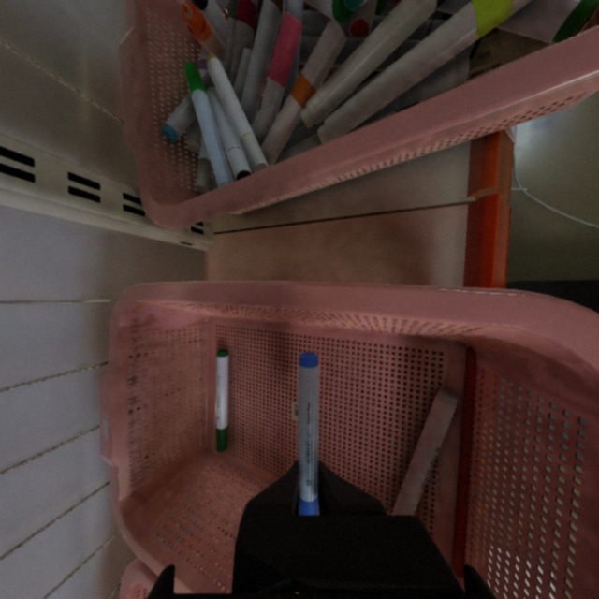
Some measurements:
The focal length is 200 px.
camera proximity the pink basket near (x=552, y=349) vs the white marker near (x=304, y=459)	pink basket
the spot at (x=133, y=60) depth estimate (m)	0.178
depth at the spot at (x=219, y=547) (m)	0.190
